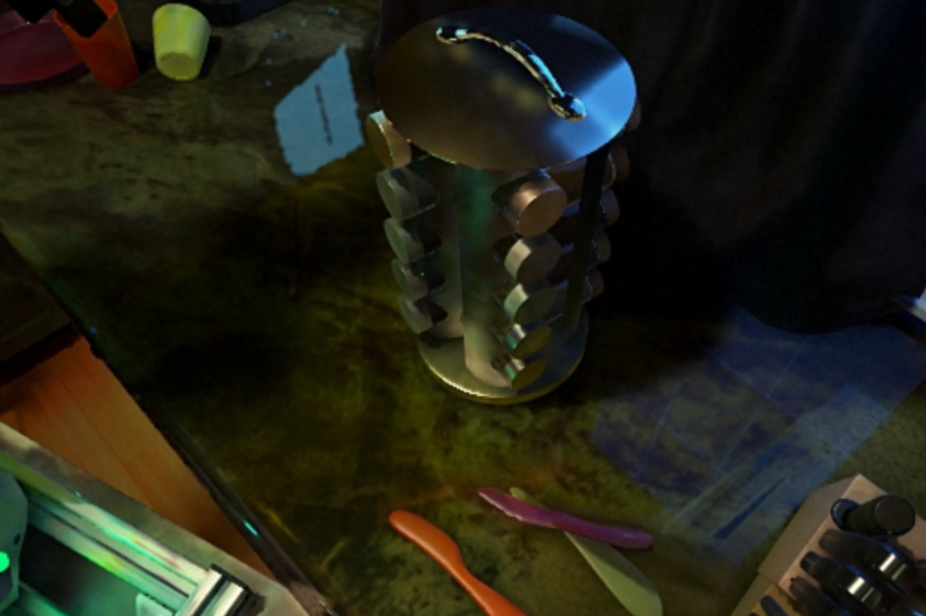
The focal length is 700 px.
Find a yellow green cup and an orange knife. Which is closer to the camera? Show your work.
Yellow green cup: at (176, 50), depth ≈ 95.5 cm
Orange knife: at (398, 519), depth ≈ 63.6 cm
Comparison: 63.6 < 95.5
Closer: orange knife
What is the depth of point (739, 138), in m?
0.71
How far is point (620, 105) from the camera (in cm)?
49.1
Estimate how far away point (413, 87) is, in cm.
48.6
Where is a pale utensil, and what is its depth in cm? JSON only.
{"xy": [635, 600], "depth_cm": 60.5}
